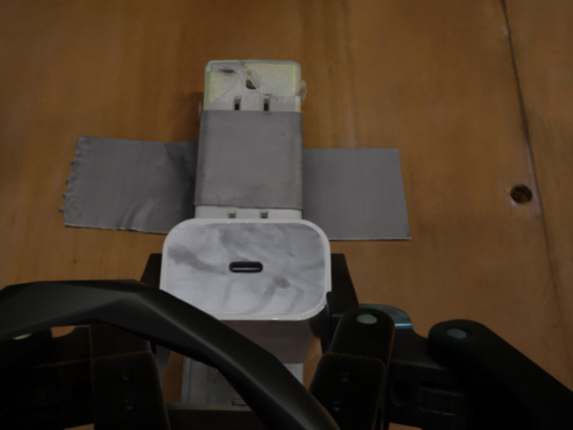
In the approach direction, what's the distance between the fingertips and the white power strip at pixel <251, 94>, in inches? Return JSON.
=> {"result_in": 5.0}
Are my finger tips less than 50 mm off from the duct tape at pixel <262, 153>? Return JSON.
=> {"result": false}
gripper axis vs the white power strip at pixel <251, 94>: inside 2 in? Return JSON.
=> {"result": true}
